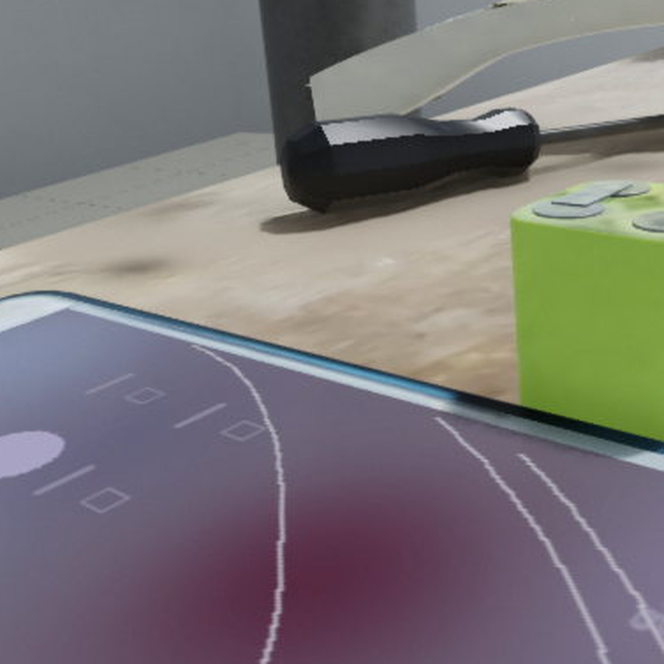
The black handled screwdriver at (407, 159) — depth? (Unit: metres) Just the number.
0.253
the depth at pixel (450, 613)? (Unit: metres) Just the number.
0.082
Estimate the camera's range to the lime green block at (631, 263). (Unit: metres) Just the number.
0.105
